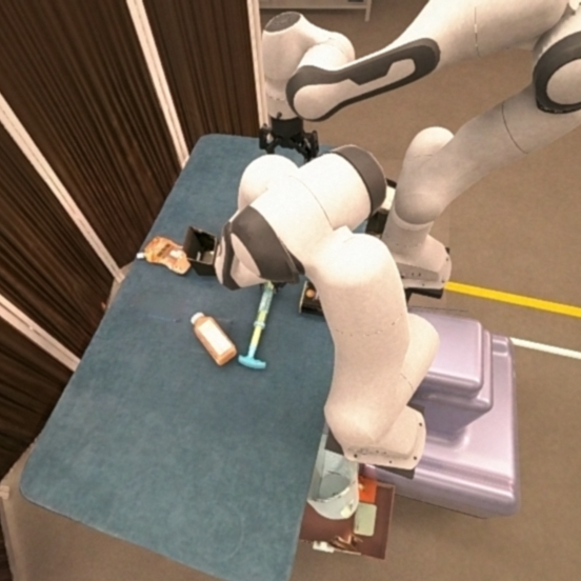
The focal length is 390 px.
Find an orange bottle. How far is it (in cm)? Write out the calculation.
Position in the image: (208, 331)
Endpoints: (197, 318), (229, 358)
Apparent span = sqrt((229 - 197)^2 + (358 - 318)^2) = 51 px
True span: about 14.6 cm
Distance from the camera = focal length * true span / apparent span = 390 * 14.6 / 51 = 111.6 cm
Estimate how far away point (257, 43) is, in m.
1.840
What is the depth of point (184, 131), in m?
1.778
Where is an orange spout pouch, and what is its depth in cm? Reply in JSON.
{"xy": [156, 252], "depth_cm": 130.3}
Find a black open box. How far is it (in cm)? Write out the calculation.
Position in the image: (198, 241)
Endpoints: (197, 274), (203, 231)
Apparent span = sqrt((203 - 197)^2 + (274 - 231)^2) = 43 px
True span: about 13.5 cm
Distance from the camera = focal length * true span / apparent span = 390 * 13.5 / 43 = 122.4 cm
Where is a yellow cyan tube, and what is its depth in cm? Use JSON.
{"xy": [266, 299], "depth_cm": 115.3}
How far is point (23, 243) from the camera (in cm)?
143.2
